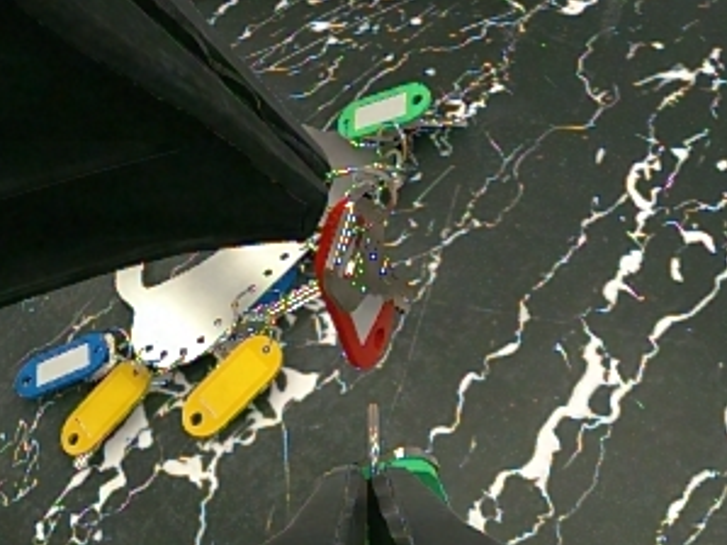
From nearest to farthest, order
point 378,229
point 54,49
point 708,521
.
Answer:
point 54,49, point 378,229, point 708,521

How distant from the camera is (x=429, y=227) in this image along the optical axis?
0.993ft

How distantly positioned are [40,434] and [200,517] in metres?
0.088

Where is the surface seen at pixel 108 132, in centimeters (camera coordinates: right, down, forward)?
(-3.8, -2.2, 10.0)

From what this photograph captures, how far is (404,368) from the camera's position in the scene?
266 mm

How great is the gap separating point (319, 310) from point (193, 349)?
54 mm

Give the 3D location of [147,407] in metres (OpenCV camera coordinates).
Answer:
(-0.089, 0.054, 0.276)

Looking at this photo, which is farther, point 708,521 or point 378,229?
point 708,521

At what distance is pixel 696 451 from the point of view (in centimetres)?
22.7

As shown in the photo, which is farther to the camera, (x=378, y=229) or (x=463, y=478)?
(x=463, y=478)

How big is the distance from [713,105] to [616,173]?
0.247 feet

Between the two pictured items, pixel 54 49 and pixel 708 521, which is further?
pixel 708 521

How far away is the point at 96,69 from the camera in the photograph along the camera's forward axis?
3.58 inches

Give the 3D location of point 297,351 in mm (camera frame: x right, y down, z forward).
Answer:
(-26, 31, 279)

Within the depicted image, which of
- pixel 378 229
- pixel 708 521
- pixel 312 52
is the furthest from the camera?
pixel 312 52

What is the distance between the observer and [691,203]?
0.945 ft

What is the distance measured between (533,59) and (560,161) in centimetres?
7.6

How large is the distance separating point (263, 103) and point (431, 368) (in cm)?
17.0

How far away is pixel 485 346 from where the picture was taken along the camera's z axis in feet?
0.872

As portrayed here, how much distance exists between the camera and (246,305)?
0.934 feet

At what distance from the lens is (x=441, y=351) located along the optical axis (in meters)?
0.268

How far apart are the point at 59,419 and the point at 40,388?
0.055 feet

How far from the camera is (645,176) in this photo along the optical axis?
300mm
